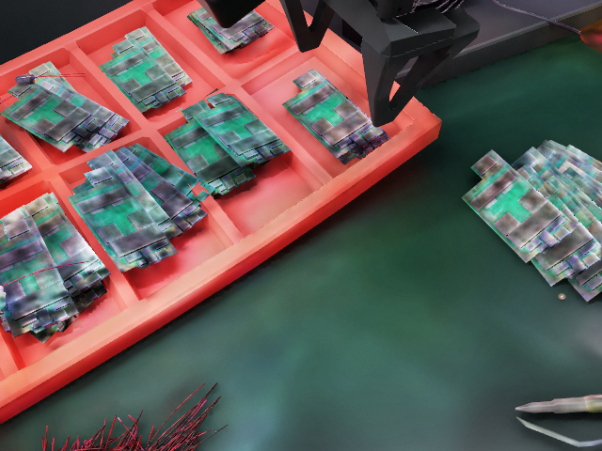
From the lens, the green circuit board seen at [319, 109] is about 0.515m away.
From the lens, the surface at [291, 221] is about 0.455m away.
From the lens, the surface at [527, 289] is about 0.439m away.
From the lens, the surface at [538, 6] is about 0.588m away.
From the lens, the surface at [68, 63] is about 0.584m away.
